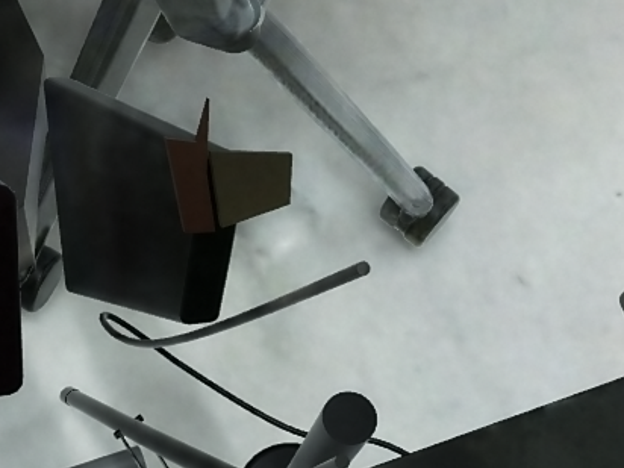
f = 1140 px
Work out how far the spot at (152, 312) is from the camera's viewpoint. Say it as you would aloud.
Answer: Six hundred forty millimetres
What is the distance between the camera and the dark rectangular box at (114, 220)? Say it as you would aloud.
Answer: Seven hundred millimetres
What distance separates the spot at (85, 230) from the camera? Say it as you would aloud.
Answer: Seven hundred eighty-one millimetres
The spot at (8, 252) is how far from the camera? Say it as you would aloud.
Answer: Four hundred ninety-three millimetres
What's the range from the camera to the spot at (124, 115)? Say it as you would aloud.
Answer: Six hundred sixty-six millimetres
I need the actual distance from the spot at (8, 252) to the dark rectangular box at (114, 220), not the on-screen one. Say it as you would aloud.
Answer: Two hundred seven millimetres
how far the spot at (124, 115) from the spot at (85, 230)
Say it as you would aloud.
Answer: One hundred forty-one millimetres
